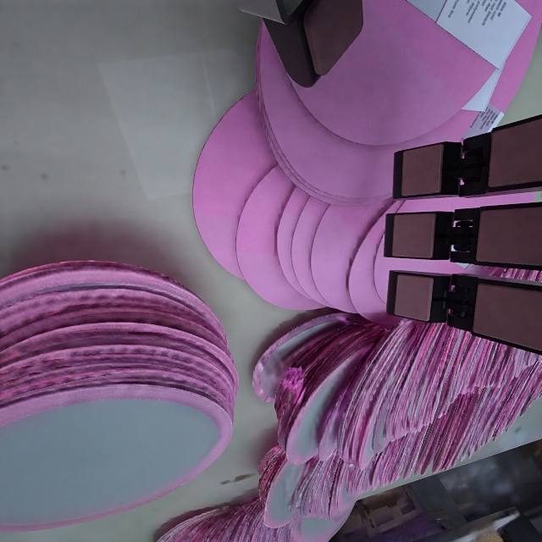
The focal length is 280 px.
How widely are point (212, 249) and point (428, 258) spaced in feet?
0.509

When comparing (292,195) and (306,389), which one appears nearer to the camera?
(292,195)

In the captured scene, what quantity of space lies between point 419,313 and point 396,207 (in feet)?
0.357

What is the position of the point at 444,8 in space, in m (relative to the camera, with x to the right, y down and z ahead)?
(0.096, -0.146, 0.155)

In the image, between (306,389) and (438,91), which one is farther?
(306,389)

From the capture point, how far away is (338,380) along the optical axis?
0.271m

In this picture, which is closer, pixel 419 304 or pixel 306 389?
pixel 419 304

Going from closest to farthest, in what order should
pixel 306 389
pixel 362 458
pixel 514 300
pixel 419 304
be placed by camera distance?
pixel 514 300, pixel 419 304, pixel 306 389, pixel 362 458

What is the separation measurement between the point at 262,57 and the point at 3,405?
206 mm

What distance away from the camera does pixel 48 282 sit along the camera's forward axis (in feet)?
0.469

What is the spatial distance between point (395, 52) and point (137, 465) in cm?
29.9

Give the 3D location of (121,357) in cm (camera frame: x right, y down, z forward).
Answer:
(-7.4, 4.3, 13.9)

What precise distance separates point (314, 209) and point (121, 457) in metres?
0.210

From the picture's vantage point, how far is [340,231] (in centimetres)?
23.3

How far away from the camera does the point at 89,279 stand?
14.9 cm

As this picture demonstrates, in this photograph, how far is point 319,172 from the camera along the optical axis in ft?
0.630

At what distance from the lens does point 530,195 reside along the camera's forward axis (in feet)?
0.835

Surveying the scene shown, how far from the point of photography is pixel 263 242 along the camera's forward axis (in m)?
0.235

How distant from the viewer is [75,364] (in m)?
0.132

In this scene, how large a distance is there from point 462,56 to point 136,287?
24.2cm

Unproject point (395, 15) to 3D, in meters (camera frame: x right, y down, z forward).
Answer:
(0.068, -0.139, 0.152)

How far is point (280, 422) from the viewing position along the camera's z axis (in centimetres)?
26.6

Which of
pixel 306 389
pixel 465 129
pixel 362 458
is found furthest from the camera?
pixel 362 458
